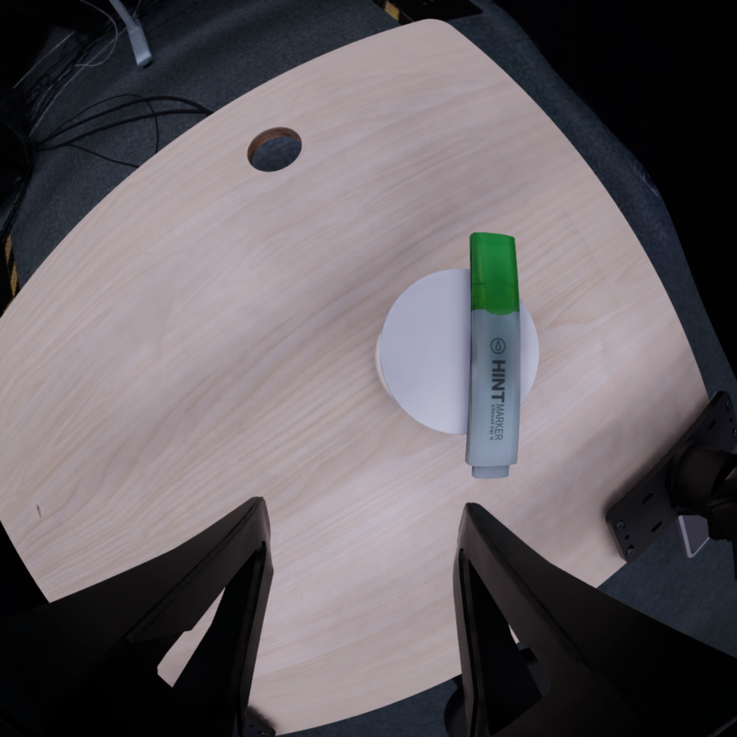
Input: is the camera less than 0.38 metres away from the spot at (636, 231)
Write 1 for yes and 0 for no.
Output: 0
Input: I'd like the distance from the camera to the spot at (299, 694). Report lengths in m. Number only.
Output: 0.273
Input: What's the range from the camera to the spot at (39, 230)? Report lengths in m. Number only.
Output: 0.887
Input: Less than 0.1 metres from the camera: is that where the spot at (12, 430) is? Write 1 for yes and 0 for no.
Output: 0
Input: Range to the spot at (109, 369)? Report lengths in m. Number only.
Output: 0.273
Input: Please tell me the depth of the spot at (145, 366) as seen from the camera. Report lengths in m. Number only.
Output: 0.273
